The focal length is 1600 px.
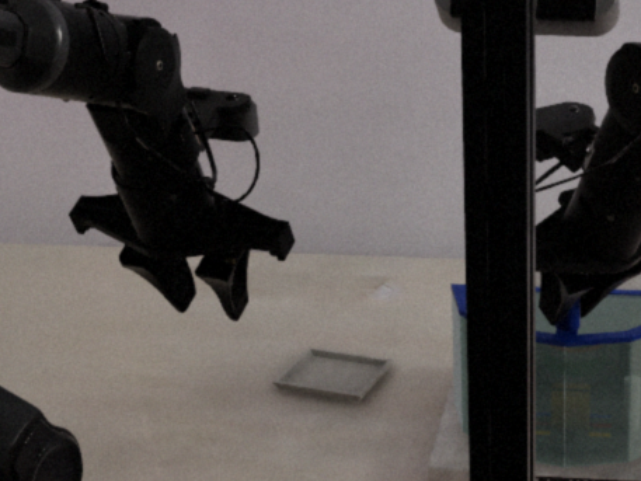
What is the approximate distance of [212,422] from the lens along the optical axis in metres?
1.35

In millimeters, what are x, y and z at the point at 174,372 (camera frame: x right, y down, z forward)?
(-130, 118, 1448)

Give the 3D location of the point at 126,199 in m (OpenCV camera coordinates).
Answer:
(-0.127, -0.027, 1.072)

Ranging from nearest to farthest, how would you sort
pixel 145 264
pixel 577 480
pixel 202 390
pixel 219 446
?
1. pixel 145 264
2. pixel 577 480
3. pixel 219 446
4. pixel 202 390

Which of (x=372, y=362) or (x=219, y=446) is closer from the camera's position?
(x=219, y=446)

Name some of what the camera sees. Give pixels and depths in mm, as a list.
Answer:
- dish [337,377]: 1411 mm

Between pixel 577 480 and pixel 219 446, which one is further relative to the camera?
pixel 219 446

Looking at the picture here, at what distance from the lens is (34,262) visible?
5.593 ft

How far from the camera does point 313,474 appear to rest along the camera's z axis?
1.26 meters

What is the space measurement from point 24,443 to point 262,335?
607mm

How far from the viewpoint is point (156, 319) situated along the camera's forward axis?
5.107 feet

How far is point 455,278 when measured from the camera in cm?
160.8

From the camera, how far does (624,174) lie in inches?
41.08

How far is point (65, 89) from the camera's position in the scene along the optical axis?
0.95 m

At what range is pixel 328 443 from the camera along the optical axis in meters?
1.31

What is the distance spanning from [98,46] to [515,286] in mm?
315

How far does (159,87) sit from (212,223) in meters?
0.13

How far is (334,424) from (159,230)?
1.072ft
